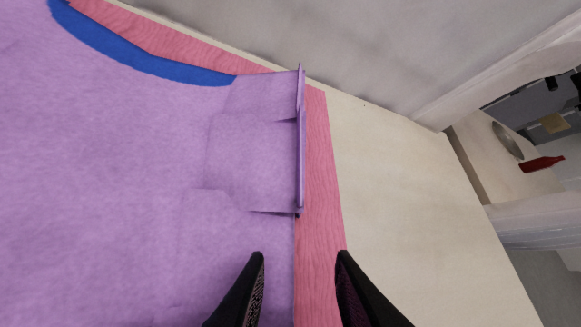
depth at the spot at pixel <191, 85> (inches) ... 6.6
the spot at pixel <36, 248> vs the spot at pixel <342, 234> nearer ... spot at pixel <36, 248>
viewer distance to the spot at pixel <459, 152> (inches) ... 28.6
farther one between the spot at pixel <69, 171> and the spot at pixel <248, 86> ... spot at pixel <248, 86>
